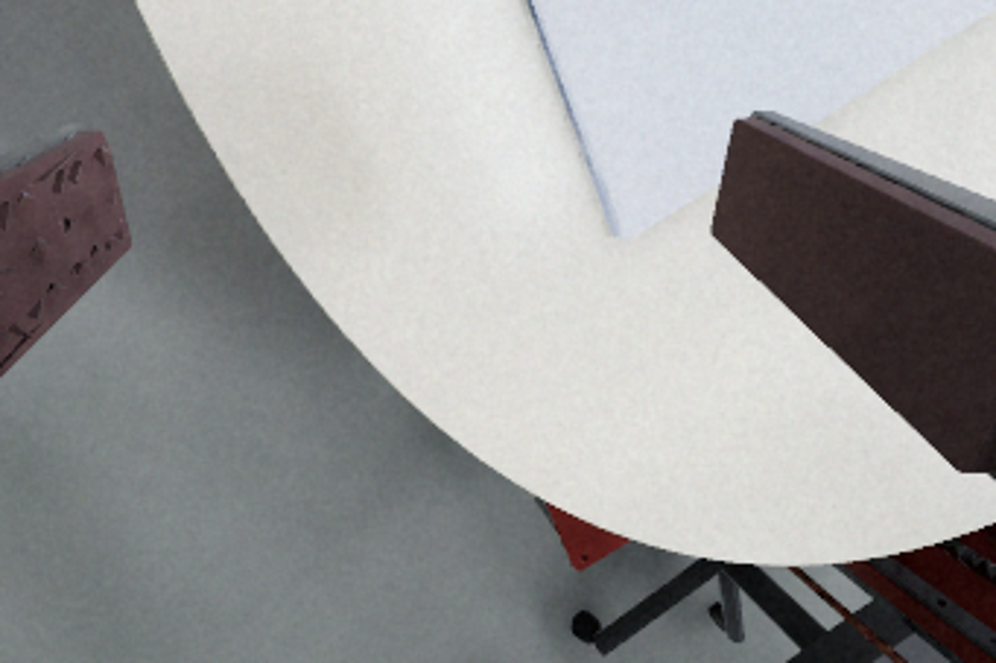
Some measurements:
* **measured fingertip distance to the spot at pixel (448, 170):** 98 millimetres
* **the spot at pixel (515, 135) left/right of gripper:** Right
* **fingers to the spot at pixel (515, 135) forward along the gripper's pointing direction:** 101 millimetres
